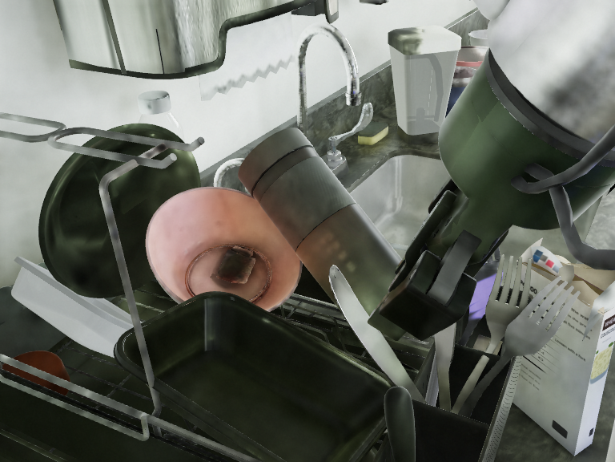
In terms of depth, which comes first from the camera: point (222, 300) or the fork located at (519, 334)?
The fork located at (519, 334).
Please report the distance between the lens and the knife located at (340, 291). I need it in inches.
15.5 inches.
point (596, 95) or point (154, 346) nearer to camera
Point (596, 95).
Is point (231, 272) located more distant from the camera compared to point (485, 382)? (Y/N)
Y.
In this picture, how far from the camera is point (48, 253), in inches?
22.3 inches.
Depth estimate for point (298, 457), please. I need it in inches.
17.1 inches.
